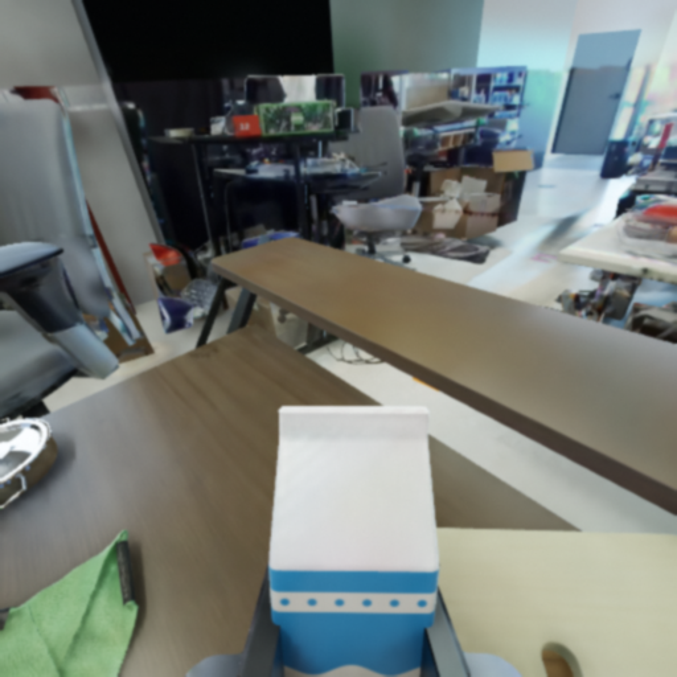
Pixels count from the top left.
How far are the spot at pixel [402, 626] and the spot at pixel [127, 415] from each other? Use centimetres. Digits only. Answer: 43.5
Give the depth of the silver pot at [40, 471] relative to the camera. Use centimetres. Digits only. Answer: 34.4
Of the spot at pixel [282, 440] and the spot at pixel [200, 430], which has the smaller depth? Answer: spot at pixel [282, 440]
Who's closer to the camera, the spot at pixel [590, 503] or the spot at pixel [127, 415]? Answer: spot at pixel [127, 415]
Does the spot at pixel [217, 415] lie farther from the camera than the spot at pixel [402, 626]? Yes or no? Answer: yes
For this image, determine the depth of the spot at pixel [520, 349]. Use centimetres. Digits only. Answer: 26.6
